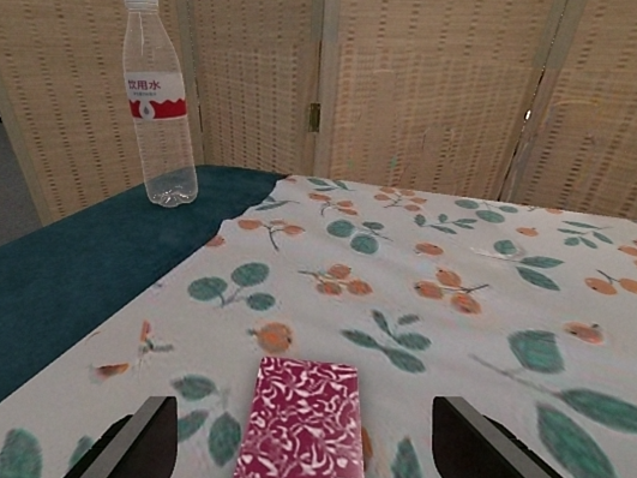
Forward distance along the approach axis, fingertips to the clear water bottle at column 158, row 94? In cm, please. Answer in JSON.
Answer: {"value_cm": 25.4}
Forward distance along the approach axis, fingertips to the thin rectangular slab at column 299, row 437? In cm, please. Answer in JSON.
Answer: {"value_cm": 5.9}
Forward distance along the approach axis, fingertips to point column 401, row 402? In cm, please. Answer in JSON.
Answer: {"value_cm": 8.4}
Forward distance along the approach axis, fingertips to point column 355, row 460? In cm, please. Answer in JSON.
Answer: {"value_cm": 5.0}
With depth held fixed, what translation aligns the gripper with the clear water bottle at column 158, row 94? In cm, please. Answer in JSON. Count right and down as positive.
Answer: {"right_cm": -13.7, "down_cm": -20.3}
